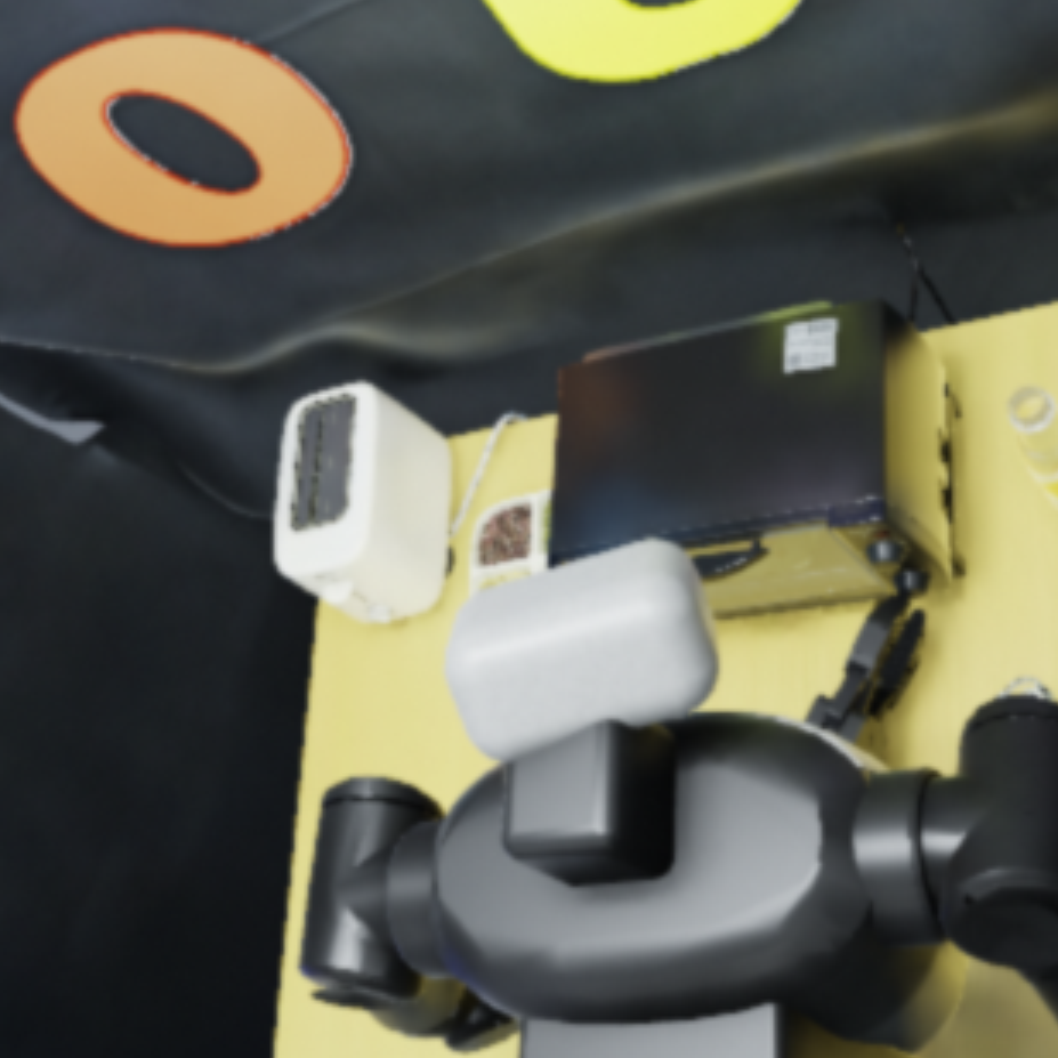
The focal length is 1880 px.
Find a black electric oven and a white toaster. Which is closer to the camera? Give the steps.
Black electric oven: pixel (802, 501), depth ≈ 171.1 cm
White toaster: pixel (378, 474), depth ≈ 203.8 cm
Comparison: 171.1 < 203.8
Answer: black electric oven
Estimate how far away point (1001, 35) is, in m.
1.68
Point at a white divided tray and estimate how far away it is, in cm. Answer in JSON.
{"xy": [535, 552], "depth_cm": 206.8}
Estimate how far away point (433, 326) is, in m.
2.17
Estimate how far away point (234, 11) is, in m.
1.72
